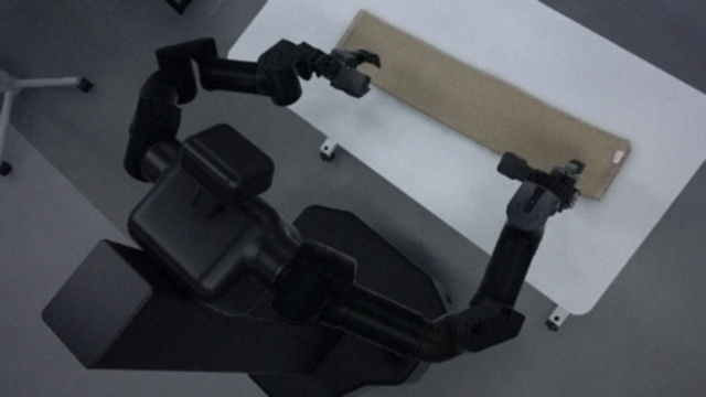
**Question:** camera to the surface at <643, 224> distance pls
I need it in feet. Just the number.
**Answer:** 5.4

**Question:** How far into the scene is the surface at <192, 156>, counting from the camera (feet)? Just the number.
**Answer:** 4.1

**Question:** Does the surface at <129, 386> or the surface at <323, 115> sit farther from the camera?
**Answer:** surface at <129, 386>

**Question:** nearer the camera? the surface at <159, 124> or the surface at <382, 242>
**Answer:** surface at <159, 124>

**Question:** Is the surface at <213, 270> less than 2 ft out from the lens? Yes or no?
**Answer:** no

**Question:** distance the surface at <129, 386> and the surface at <323, 115>
I need it in feet. Just the number.
**Answer:** 4.8

